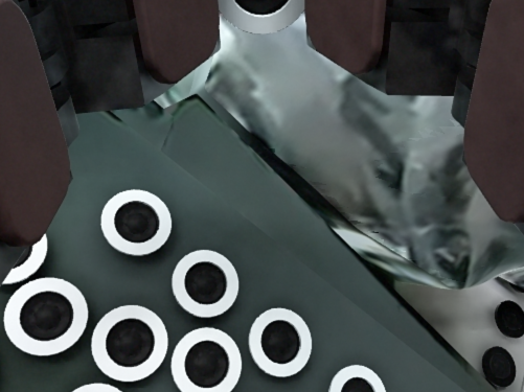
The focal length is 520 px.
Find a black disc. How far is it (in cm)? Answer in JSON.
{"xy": [503, 375], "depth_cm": 32.4}
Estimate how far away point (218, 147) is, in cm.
25.2
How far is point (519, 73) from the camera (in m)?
0.064
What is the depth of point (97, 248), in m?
0.202
